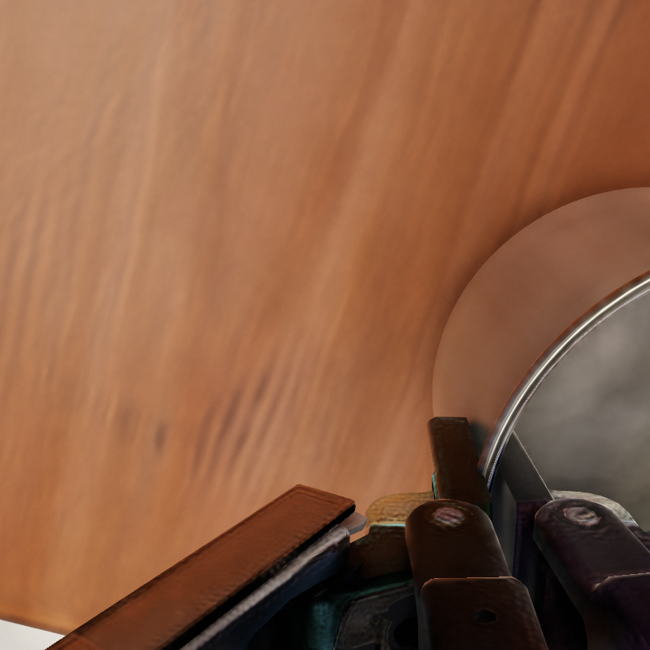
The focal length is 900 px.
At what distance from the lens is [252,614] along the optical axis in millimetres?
104

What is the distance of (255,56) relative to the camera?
20.4 centimetres

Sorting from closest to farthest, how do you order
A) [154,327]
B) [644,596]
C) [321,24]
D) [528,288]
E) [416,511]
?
1. [644,596]
2. [416,511]
3. [528,288]
4. [321,24]
5. [154,327]

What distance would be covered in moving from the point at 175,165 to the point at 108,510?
0.304 feet

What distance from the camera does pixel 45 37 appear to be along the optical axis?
0.203 meters

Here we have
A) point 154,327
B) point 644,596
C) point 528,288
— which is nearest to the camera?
point 644,596

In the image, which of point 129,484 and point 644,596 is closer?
point 644,596

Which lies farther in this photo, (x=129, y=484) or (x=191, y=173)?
(x=129, y=484)

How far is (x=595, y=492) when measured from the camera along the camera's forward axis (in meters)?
0.218

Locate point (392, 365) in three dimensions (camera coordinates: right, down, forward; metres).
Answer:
(0.017, 0.010, 0.225)

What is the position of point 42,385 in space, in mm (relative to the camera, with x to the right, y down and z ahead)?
(-71, 15, 227)

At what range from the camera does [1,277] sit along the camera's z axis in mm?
219

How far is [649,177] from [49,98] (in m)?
0.140

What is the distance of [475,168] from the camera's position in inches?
8.30

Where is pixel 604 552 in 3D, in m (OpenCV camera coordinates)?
(0.036, 0.029, 0.115)

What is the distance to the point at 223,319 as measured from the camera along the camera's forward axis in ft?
0.727

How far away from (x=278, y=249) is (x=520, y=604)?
0.133 m

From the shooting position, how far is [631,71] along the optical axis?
205 millimetres

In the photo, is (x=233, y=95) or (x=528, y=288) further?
(x=233, y=95)

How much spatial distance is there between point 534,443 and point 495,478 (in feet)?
0.230

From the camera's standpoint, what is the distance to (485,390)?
0.531 feet

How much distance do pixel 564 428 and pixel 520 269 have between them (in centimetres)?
5.2

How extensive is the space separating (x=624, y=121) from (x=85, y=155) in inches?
4.89
